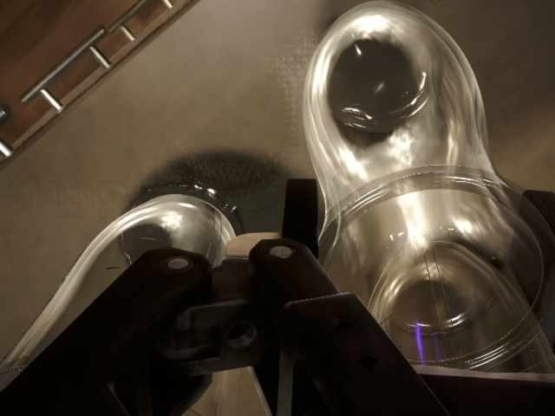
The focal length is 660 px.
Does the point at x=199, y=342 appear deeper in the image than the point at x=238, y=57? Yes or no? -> no
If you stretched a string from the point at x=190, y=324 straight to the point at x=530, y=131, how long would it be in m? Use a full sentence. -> The direct distance between the point at x=190, y=324 and the point at x=530, y=131 works out to 0.246 m.
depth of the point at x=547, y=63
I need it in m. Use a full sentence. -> From the viewpoint of this photo, the point at x=547, y=63 is 0.298 m away.
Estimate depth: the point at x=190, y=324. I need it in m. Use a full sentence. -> Measured from the camera, the point at x=190, y=324 is 0.116 m away.
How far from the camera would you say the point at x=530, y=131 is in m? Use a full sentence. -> Along the camera's viewing axis, the point at x=530, y=131 is 0.313 m out.
